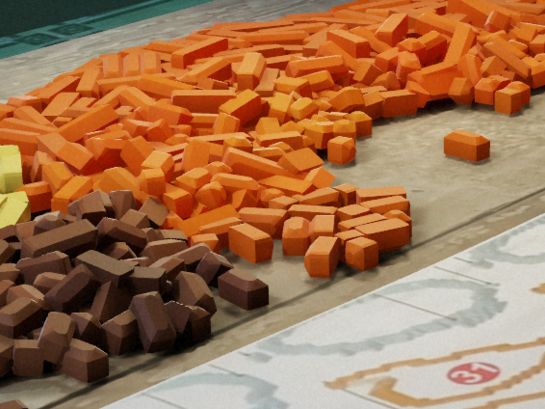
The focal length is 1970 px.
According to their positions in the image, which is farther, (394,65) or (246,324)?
(394,65)

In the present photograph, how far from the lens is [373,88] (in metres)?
0.694

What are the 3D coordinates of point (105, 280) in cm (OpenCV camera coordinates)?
(-4.4, 2.0, 51.3)

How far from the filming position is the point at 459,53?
2.344 feet

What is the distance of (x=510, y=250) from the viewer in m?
0.559

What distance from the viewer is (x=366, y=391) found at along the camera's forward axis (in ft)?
1.555

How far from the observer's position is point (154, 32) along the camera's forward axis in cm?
81.9

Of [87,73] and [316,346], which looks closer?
[316,346]

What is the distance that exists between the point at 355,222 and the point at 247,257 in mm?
33

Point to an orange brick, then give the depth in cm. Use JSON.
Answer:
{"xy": [322, 261], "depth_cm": 54.6}

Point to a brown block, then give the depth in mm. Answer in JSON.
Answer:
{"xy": [252, 295], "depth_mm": 527}

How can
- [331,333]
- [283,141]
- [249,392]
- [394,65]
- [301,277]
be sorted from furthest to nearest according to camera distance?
[394,65]
[283,141]
[301,277]
[331,333]
[249,392]

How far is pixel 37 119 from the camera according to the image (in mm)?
660

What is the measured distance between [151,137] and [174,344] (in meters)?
0.134

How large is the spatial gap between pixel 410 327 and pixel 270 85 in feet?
0.627

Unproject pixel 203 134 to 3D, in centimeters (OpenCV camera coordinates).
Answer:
(-2.2, -2.3, 63.5)

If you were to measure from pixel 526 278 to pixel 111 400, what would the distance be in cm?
12.8

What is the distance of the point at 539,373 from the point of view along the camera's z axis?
1.576 feet

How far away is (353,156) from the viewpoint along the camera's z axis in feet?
2.113
